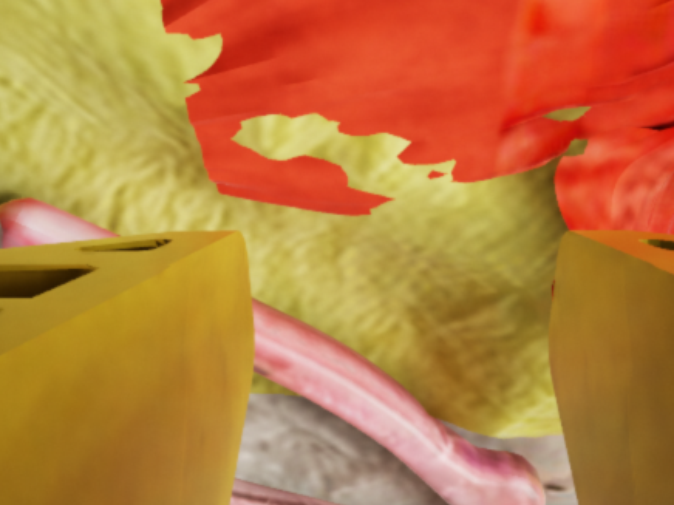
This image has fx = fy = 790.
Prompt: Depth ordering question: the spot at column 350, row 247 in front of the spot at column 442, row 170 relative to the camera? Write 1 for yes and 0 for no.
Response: 0

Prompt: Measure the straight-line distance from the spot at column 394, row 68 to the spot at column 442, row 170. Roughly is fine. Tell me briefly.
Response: Estimated: 2 centimeters.

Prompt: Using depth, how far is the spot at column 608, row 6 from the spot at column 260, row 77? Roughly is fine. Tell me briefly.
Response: roughly 5 centimeters

